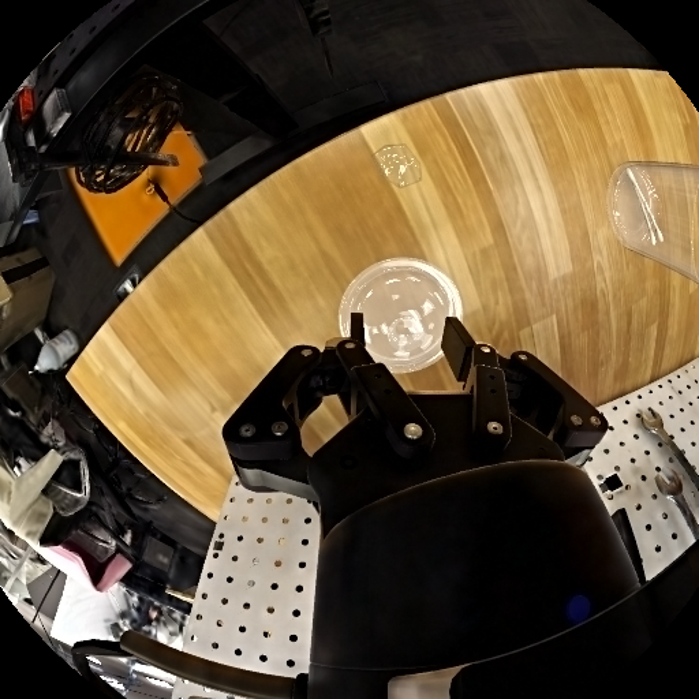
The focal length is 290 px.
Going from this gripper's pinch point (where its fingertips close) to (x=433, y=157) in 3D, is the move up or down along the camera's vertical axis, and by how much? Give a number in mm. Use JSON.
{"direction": "up", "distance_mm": 116}

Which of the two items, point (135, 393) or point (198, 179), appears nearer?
point (135, 393)

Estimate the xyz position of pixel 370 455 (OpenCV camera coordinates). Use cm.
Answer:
(0.6, 2.9, 7.7)

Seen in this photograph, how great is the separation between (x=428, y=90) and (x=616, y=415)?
37.83 inches

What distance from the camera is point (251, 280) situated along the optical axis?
0.687 ft

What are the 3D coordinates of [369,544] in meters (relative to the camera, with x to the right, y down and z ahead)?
(0.003, 0.033, 0.041)

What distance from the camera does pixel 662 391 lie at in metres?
0.22

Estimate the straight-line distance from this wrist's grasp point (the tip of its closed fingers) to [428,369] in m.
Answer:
0.08

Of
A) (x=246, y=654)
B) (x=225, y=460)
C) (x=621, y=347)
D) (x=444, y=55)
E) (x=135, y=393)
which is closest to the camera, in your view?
(x=246, y=654)

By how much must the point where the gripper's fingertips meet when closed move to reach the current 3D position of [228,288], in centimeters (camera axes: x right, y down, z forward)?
(-12.8, -3.5, 4.1)

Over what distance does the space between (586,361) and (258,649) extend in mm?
415

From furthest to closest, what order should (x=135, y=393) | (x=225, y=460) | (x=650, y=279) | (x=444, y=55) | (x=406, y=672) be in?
(x=444, y=55)
(x=225, y=460)
(x=135, y=393)
(x=650, y=279)
(x=406, y=672)

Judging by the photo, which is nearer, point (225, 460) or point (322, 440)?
point (322, 440)

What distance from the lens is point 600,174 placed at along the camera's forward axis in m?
0.14

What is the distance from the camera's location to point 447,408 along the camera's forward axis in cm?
9.4

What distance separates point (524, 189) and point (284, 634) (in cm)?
40.4

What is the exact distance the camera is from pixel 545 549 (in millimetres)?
28

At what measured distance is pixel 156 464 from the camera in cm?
34.9

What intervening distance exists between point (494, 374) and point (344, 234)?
140mm

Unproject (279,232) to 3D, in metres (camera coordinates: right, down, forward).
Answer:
(-0.050, -0.083, 0.191)

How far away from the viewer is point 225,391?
26.5 centimetres

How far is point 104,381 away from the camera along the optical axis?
10.73 inches

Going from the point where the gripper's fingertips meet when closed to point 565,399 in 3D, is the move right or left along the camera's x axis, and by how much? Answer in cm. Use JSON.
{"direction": "right", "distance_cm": 5.2}

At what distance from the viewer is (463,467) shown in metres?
0.07

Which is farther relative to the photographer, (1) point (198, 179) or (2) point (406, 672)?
(1) point (198, 179)

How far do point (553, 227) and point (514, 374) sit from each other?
147 mm

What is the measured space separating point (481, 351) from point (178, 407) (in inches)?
11.95
